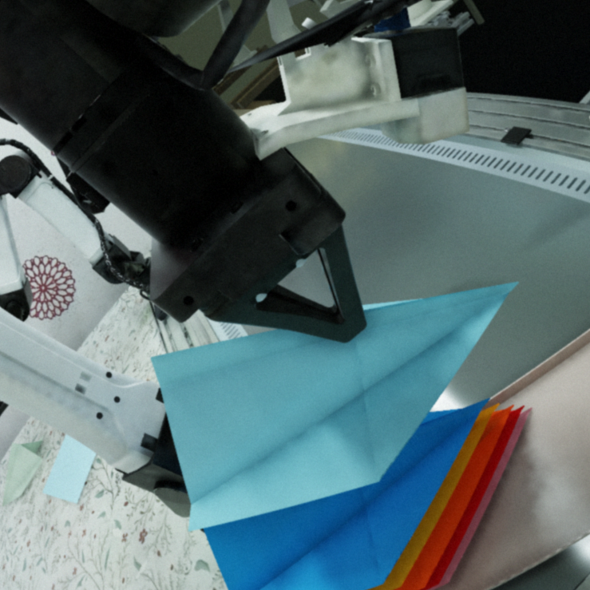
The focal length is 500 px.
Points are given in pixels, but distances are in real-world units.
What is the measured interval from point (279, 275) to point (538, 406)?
23.5 centimetres

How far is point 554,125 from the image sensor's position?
0.519 meters

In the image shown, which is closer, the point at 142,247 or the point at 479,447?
the point at 479,447

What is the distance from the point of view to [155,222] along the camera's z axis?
17.3 cm

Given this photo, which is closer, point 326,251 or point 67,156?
point 67,156

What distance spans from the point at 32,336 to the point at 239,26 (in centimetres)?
27.7

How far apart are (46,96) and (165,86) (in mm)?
39

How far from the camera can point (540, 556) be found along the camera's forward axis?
252 millimetres

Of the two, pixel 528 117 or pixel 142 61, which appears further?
pixel 528 117

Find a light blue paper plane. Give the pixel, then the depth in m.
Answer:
(309, 424), 0.244 m

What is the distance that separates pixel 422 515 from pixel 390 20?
25.2 centimetres

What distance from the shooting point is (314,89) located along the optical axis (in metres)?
0.181

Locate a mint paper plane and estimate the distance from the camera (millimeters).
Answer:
(17,464), 962 millimeters

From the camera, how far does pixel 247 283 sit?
0.531 feet

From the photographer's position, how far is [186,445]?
23.7 cm

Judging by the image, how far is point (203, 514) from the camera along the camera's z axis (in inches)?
8.98

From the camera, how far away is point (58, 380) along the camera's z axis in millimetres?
310

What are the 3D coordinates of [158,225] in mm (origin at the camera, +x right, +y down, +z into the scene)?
(-49, -26, 175)

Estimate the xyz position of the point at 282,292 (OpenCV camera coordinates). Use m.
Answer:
(-0.006, -0.001, 0.233)
